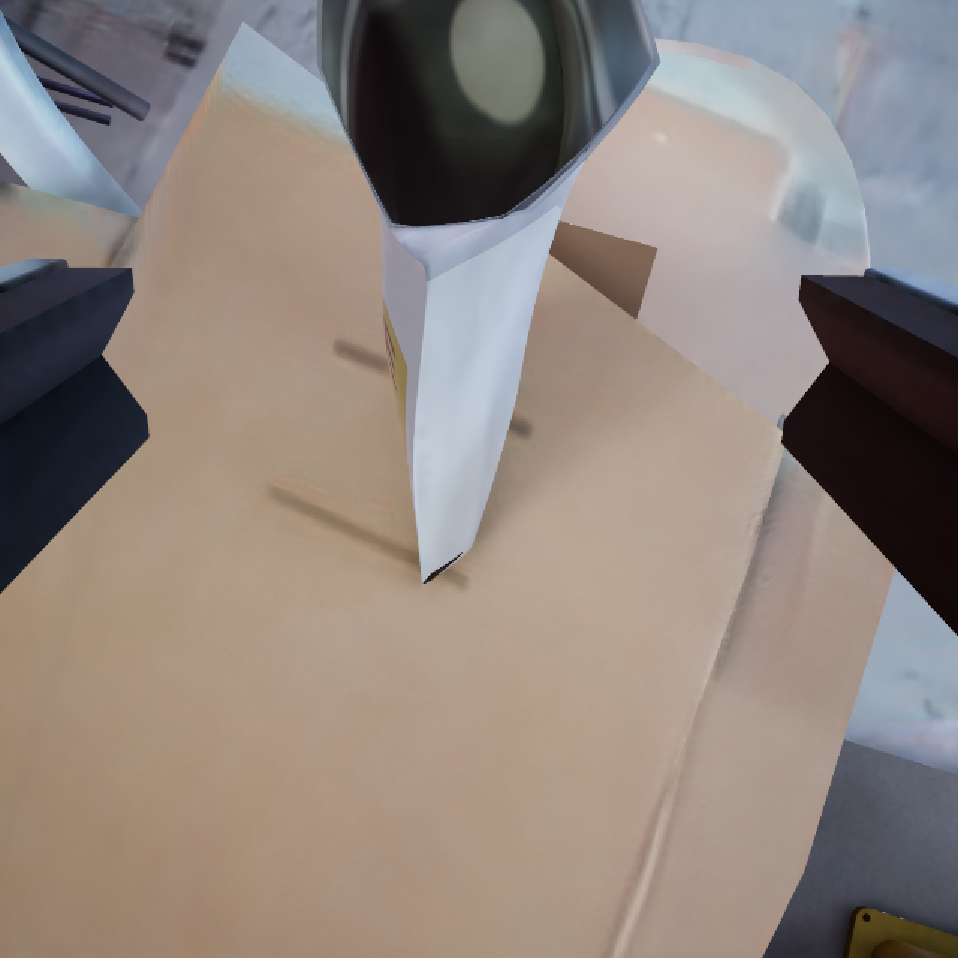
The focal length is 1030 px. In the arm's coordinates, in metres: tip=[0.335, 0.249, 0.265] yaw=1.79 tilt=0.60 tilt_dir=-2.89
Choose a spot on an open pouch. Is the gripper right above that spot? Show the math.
Open pouch: at (491, 84)
Going straight down, the gripper lands at: (476, 591)
Offset right in the image ≈ 0.004 m
Offset up in the image ≈ 0.089 m
Image right, in the arm's axes = (cos(yaw), sin(yaw)) = (cos(1.79), sin(1.79)) = (-0.217, 0.976)
Image up, in the arm's axes = (-sin(yaw), cos(yaw)) = (-0.976, -0.217)
Move = offset right × image right + offset up × image up = 0.004 × (-0.217, 0.976) + 0.089 × (-0.976, -0.217) = (-0.088, -0.015) m
Target = tip + move = (0.335, 0.249) + (-0.088, -0.015) = (0.247, 0.234) m
Length of the move = √((-0.088)² + (-0.015)²) = 0.089 m
Lined up (within 0.02 m)? 0.089 ≥ 0.02, so no
